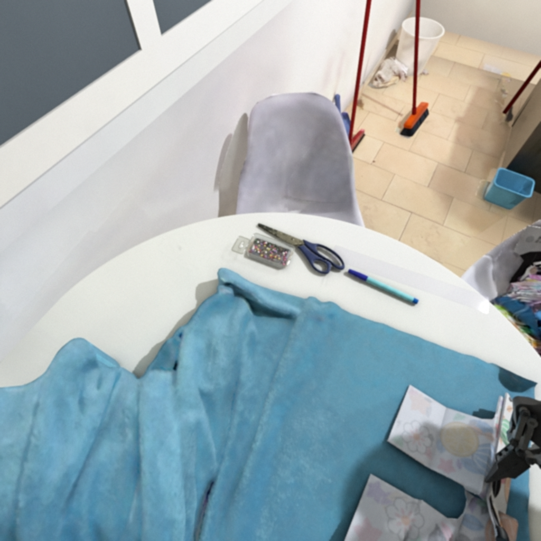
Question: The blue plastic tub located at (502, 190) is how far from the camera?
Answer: 1682mm.

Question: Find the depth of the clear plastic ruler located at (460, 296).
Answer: 638mm.

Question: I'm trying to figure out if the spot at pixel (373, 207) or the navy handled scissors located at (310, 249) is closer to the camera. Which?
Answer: The navy handled scissors located at (310, 249).

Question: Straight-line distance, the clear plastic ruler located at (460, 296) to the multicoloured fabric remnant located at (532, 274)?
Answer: 516mm.

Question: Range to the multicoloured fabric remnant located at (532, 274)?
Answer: 964mm.

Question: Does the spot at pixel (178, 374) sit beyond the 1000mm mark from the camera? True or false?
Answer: False.

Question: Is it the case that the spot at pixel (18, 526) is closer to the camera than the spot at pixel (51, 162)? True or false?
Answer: True.

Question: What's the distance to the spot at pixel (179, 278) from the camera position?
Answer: 641mm.

